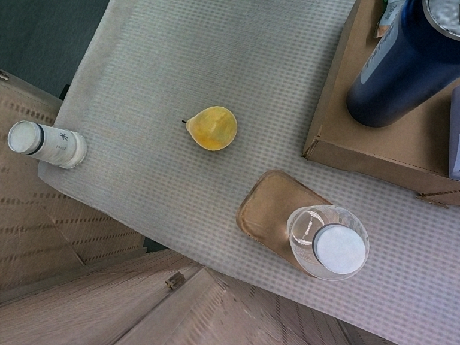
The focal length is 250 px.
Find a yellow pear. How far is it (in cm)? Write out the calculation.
Location: (211, 121)
Edges: (193, 138), (235, 118)
Apparent size = sqrt((235 - 193)**2 + (138 - 118)**2) = 47 px
Physical size ~ 7.6 cm
Distance = focal length * physical size / apparent size = 250 * 7.6 / 47 = 40.4 cm
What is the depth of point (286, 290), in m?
0.402
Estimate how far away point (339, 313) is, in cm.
38.5
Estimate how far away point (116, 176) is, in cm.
47.9
